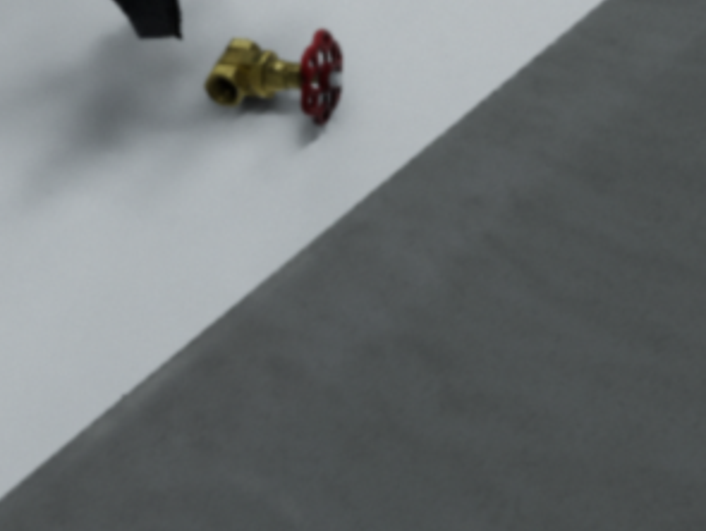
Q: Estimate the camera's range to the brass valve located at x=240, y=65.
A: 0.952 m.
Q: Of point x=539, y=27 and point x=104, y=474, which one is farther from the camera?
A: That's point x=539, y=27.
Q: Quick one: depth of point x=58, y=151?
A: It's 0.932 m away.
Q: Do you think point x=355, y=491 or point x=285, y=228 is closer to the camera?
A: Point x=355, y=491, by the look of it.
